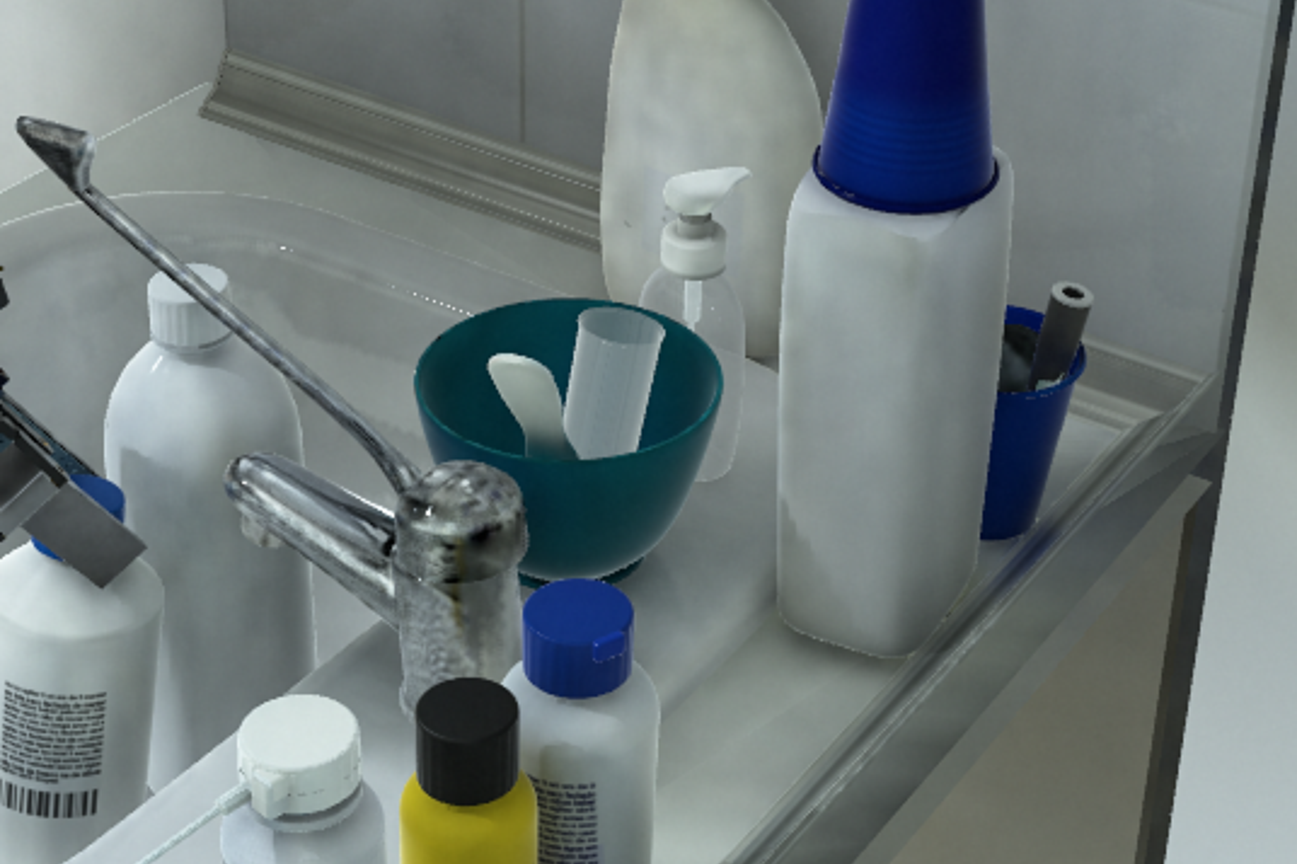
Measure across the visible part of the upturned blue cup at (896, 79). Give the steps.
Physical size ~ 5.8 cm
Opposite edges: (832, 79), (989, 79)
Size in pixels = 989 - 832 = 157 px
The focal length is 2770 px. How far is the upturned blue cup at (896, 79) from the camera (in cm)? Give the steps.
Depth = focal length * physical size / size in pixels = 2770 * 5.8 / 157 = 102.3 cm
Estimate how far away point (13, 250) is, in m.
1.338
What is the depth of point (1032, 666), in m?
1.170
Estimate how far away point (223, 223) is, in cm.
137.0
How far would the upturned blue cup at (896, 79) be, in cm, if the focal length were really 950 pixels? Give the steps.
Depth = focal length * physical size / size in pixels = 950 * 5.8 / 157 = 35.1 cm
